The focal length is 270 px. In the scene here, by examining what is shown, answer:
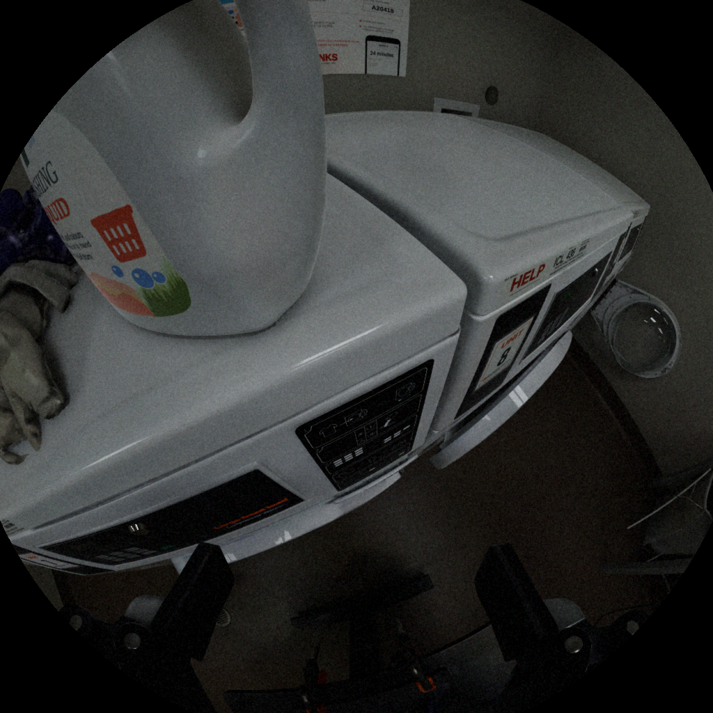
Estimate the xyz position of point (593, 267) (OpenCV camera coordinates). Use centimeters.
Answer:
(40.0, -15.0, 31.5)

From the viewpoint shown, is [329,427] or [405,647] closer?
[329,427]

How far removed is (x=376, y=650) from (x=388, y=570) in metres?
0.537

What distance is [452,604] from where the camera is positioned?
2.600 ft

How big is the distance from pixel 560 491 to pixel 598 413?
0.631 m

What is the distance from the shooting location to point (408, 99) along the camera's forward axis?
623 millimetres

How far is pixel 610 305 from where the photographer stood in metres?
0.953

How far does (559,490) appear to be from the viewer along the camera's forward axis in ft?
3.386

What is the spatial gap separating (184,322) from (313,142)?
0.343ft

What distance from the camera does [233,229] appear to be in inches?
3.39

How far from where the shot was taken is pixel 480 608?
765 mm

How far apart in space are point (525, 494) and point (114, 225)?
154.4 cm

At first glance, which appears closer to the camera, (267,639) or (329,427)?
(329,427)

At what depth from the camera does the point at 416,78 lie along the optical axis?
552 millimetres

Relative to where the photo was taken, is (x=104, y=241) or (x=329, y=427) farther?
(x=329, y=427)

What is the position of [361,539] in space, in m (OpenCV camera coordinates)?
(0.019, 0.786, 0.981)

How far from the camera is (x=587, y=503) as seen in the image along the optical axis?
0.966 metres
